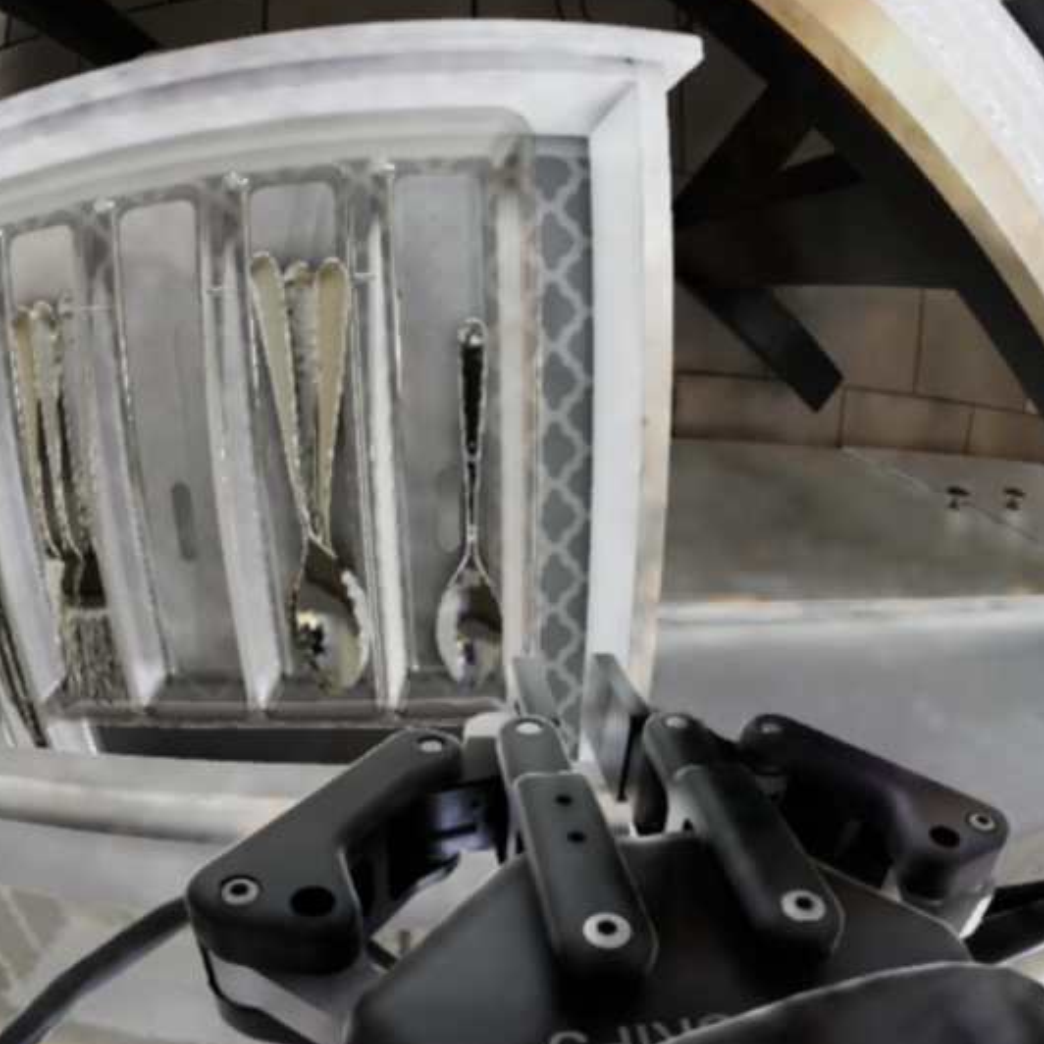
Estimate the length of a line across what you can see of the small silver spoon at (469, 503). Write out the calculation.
Real span: about 17.5 cm
Opposite edges: (469, 319), (469, 688)
Span in pixels = 688 - 319 = 369 px
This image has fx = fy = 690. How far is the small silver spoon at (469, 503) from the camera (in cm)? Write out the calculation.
Distance from the camera = focal length * real span / span in pixels = 690 * 17.5 / 369 = 32.7 cm
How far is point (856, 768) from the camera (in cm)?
10.4
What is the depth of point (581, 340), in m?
0.294
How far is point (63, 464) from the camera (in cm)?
30.1
